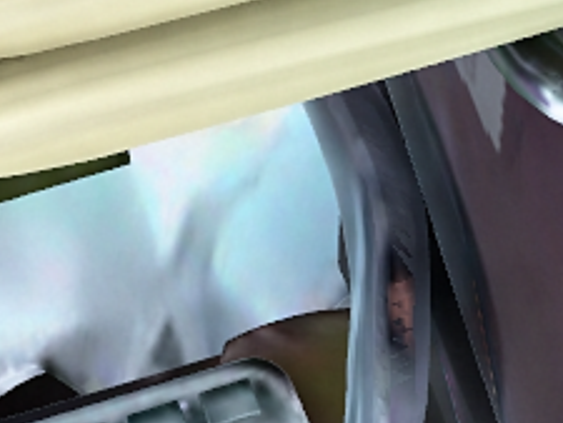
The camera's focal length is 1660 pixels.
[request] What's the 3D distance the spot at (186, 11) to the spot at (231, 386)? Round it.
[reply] 29 centimeters.
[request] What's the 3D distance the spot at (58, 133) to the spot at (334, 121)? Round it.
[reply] 18 centimeters.
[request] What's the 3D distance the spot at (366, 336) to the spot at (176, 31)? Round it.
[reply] 17 centimeters.
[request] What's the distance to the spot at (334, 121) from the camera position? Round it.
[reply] 35 centimeters.
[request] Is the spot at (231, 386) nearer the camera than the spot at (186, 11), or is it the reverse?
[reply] The spot at (186, 11).
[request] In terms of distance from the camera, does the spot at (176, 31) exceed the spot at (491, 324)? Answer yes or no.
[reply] No.
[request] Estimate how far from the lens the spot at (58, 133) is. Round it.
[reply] 17 centimeters.
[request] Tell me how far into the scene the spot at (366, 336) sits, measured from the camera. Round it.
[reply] 33 centimeters.
